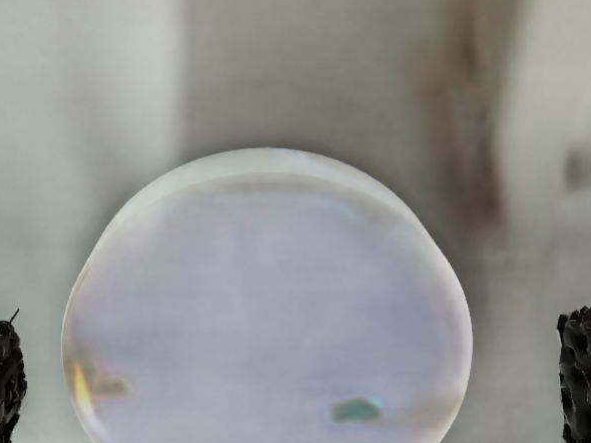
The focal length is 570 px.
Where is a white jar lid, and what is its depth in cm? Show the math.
Pixel: (225, 271)
Opposite edges: (66, 308), (467, 308)
Apparent span = 467 - 66 = 401 px
Actual span ≈ 6.3 cm
Distance from the camera = focal length · actual span / apparent span = 570 · 6.3 / 401 = 9.0 cm
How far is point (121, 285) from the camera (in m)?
0.087
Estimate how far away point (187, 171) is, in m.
0.092
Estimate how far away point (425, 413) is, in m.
0.095
